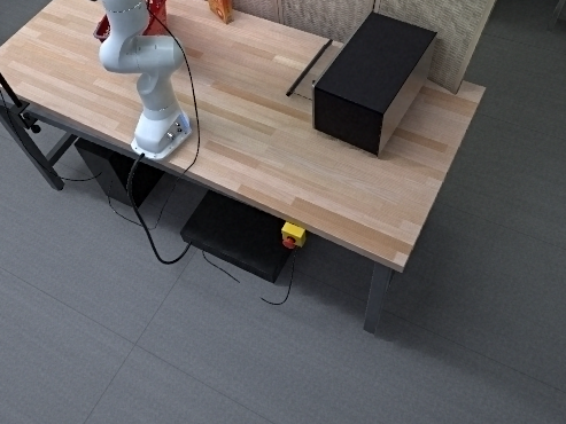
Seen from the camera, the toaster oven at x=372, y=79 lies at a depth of 1.6 metres.
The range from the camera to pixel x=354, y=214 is 1.6 metres.
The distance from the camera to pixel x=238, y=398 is 2.2 metres.
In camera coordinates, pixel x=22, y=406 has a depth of 2.2 metres.
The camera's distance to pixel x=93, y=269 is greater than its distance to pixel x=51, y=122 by 0.5 metres.
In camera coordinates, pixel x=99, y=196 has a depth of 2.7 metres.
